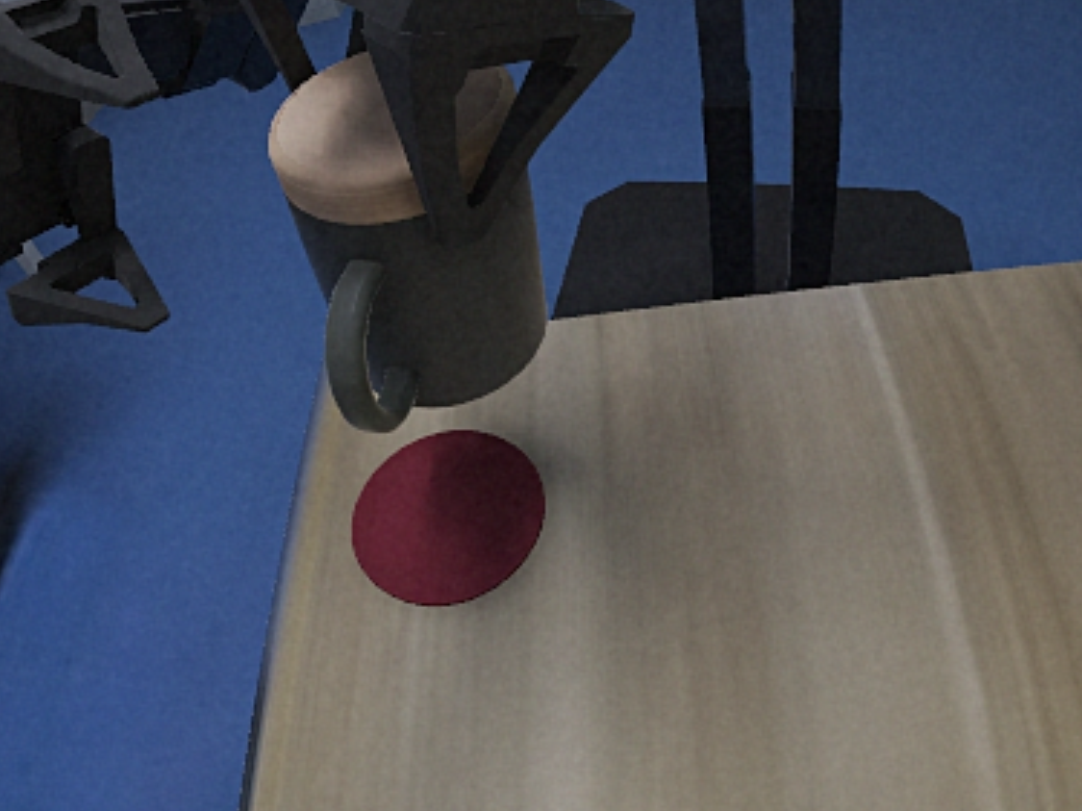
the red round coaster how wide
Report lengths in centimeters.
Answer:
9.3 cm
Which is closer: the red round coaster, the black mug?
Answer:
the black mug
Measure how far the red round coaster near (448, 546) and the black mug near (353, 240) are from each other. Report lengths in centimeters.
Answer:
17.0 cm
